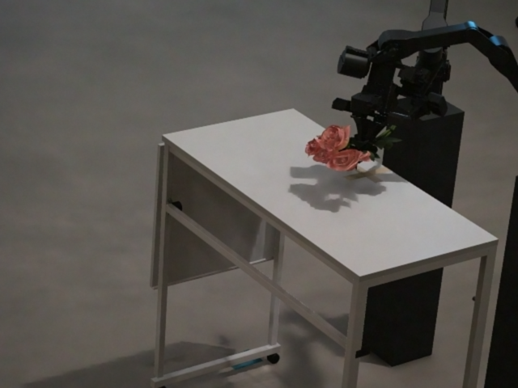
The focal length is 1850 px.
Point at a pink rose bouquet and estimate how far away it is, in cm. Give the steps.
Position in the image: (333, 149)
Edge pixels: (305, 148), (390, 148)
Span in the image = 390 - 305 = 85 px
Actual span ~ 20.4 cm
Distance = focal length * actual span / span in the image = 1850 * 20.4 / 85 = 444.0 cm
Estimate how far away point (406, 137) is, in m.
4.812
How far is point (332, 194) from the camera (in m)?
4.299
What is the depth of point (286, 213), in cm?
418.7
